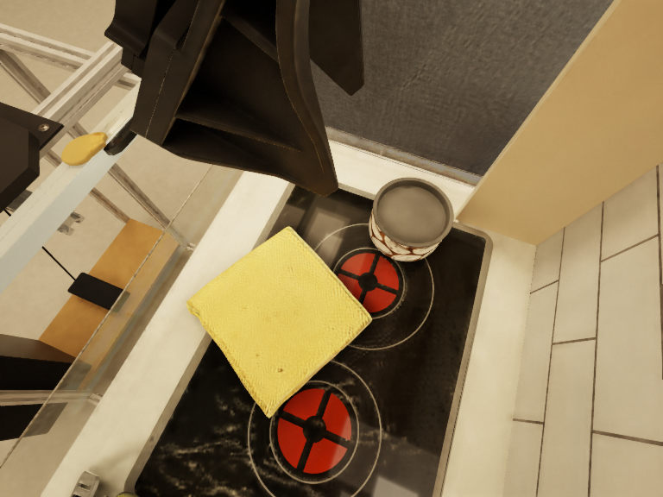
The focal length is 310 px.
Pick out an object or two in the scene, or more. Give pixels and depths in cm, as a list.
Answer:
- yellow cloth (246, 312): 23.6 cm
- round container (413, 232): 24.8 cm

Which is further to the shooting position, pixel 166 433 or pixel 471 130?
pixel 471 130

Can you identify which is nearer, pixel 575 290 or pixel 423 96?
pixel 575 290

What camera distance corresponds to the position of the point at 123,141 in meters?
0.274

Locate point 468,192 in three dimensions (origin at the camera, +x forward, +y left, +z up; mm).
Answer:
(301, -132, 54)

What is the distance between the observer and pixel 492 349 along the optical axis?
242 millimetres

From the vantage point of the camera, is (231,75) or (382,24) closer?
(231,75)

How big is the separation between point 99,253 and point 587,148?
1.211m

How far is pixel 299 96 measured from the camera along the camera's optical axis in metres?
0.093

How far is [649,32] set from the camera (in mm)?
131

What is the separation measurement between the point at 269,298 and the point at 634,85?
24.2 cm

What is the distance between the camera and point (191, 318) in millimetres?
248

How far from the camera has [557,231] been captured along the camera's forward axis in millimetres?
253

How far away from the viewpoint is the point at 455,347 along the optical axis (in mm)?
238

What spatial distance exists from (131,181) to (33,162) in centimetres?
45.4

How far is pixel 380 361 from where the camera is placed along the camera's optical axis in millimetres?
233

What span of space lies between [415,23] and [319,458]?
0.434 meters

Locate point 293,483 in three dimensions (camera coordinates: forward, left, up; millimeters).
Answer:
(202, 25, -152)
